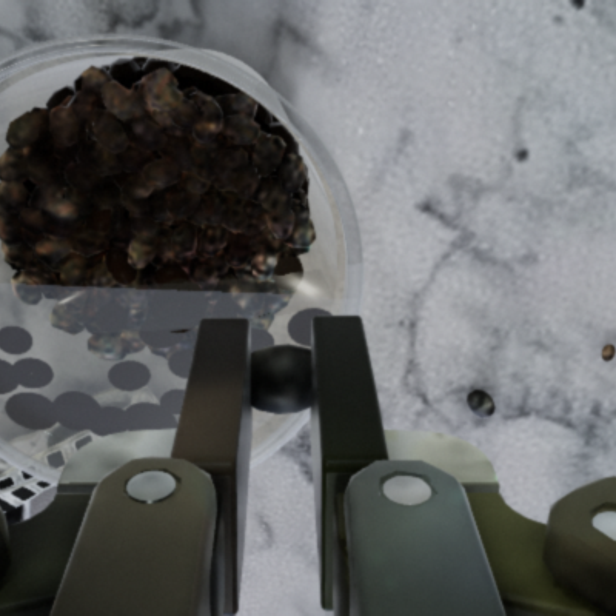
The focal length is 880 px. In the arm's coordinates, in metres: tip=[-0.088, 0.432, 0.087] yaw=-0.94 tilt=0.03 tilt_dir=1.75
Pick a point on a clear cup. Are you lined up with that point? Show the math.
Clear cup: at (26, 348)
Going straight down, the gripper lands at: (296, 185)
Error right in the picture ≈ -0.056 m
Error up in the picture ≈ -0.021 m
Picture right, in the arm's axes = (cos(yaw), sin(yaw)) = (cos(-0.94), sin(-0.94)) = (0.590, -0.808)
Picture up, in the arm's axes = (-sin(yaw), cos(yaw)) = (0.808, 0.590)
Move = error right · picture right + error up · picture up = -0.056 · (0.590, -0.808) + (-0.021) · (0.808, 0.590) = (-0.050, 0.033) m
New position = tip + move = (-0.088, 0.432) + (-0.050, 0.033) = (-0.138, 0.465) m
Distance to move = √((-0.050)² + 0.033²) = 0.060 m
Lined up (within 0.02 m)? 0.060 ≥ 0.02, so no
